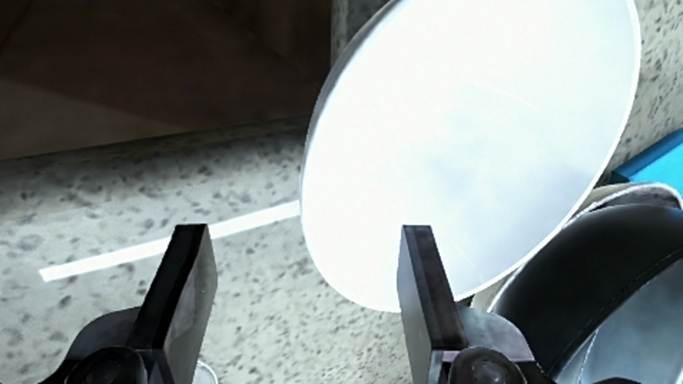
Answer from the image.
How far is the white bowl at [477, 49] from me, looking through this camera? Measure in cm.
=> 17.4 centimeters
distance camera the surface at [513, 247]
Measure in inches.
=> 7.4 inches
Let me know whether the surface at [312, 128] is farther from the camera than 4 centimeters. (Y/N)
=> Y
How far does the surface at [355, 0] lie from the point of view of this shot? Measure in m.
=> 0.166 meters
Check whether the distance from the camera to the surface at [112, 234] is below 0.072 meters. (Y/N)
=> N
